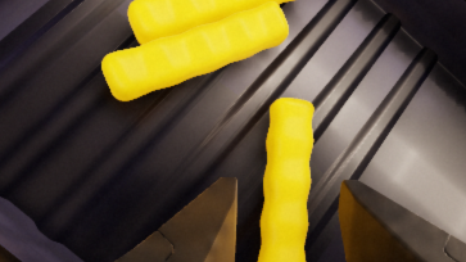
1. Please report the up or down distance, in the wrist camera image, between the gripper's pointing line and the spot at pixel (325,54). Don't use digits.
Three centimetres up
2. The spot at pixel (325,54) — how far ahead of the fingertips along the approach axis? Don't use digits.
Four centimetres
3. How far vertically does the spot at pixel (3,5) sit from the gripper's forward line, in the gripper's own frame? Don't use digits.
Five centimetres up
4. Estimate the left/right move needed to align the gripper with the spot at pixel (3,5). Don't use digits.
Eight centimetres to the left
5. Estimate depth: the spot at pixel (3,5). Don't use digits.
Twelve centimetres
